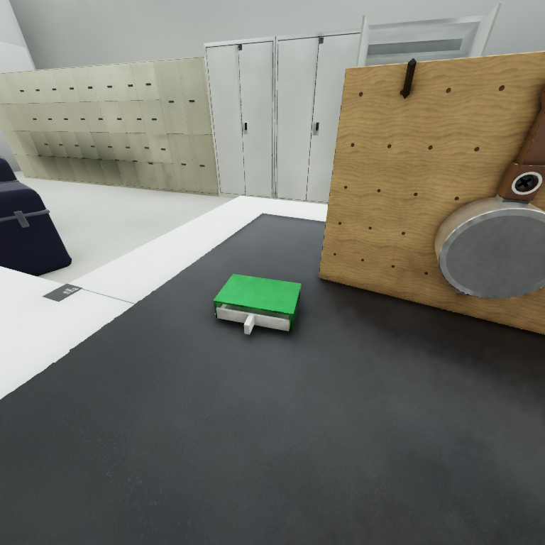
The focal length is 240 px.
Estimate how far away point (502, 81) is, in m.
0.259
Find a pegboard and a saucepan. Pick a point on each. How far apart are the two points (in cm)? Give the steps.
Pegboard: pixel (432, 155), depth ≈ 31.4 cm
Saucepan: pixel (499, 265), depth ≈ 28.7 cm
Gap in the image plane ≈ 16.0 cm
Depth gap = 31.4 - 28.7 = 2.7 cm
Distance = sqrt(gap in the image plane^2 + depth gap^2) = sqrt(16.0^2 + 2.7^2) = 16.2 cm
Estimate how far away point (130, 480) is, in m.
0.204
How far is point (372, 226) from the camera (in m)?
0.388
